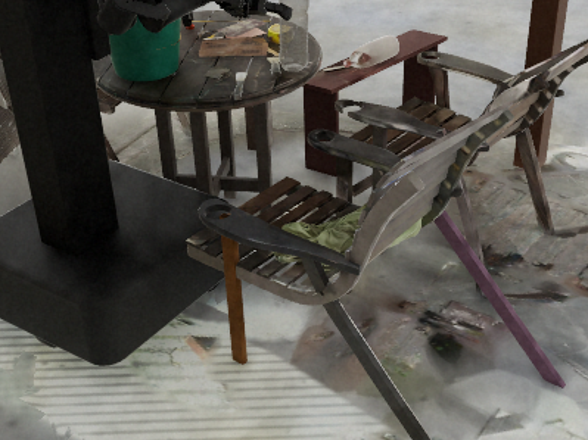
Let me know whether the clear plastic bottle seen at (295, 30) is farther from the camera than 2 meters. (Y/N)
Y.
what is distance between the brown sandpaper sheet seen at (245, 44) and the lounge chair seen at (428, 168)
(in m)
Approximately 1.01 meters.
What's the as-the-crow-flies distance from point (267, 159) to the clear plastic bottle seen at (295, 30) (m)?
Approximately 0.55 meters.
Along the viewing direction, how far away is the lounge chair seen at (428, 168) (m)?
Approximately 2.24 meters.
What's farther from the viewpoint: point (560, 24) or point (233, 318)?
Point (560, 24).
Checking: how far is the brown sandpaper sheet seen at (245, 44) from my camera right now (m)?
Approximately 3.01 meters.
